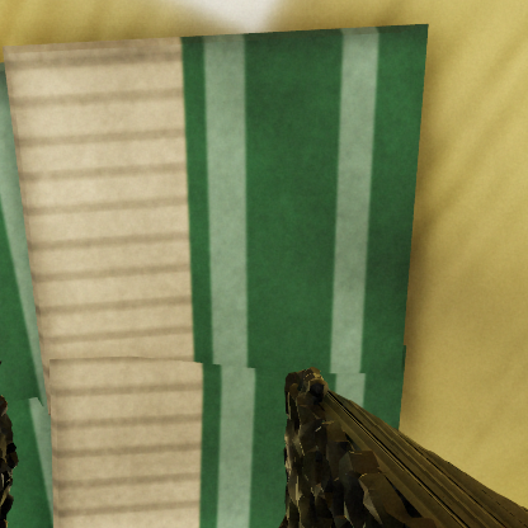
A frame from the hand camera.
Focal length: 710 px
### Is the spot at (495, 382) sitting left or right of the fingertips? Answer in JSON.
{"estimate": "right"}

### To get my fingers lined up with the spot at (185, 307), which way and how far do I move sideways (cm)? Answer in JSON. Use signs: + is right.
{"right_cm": 0.6}

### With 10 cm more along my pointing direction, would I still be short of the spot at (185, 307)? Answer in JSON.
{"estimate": false}

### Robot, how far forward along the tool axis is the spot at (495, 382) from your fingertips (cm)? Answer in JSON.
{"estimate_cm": 7.7}

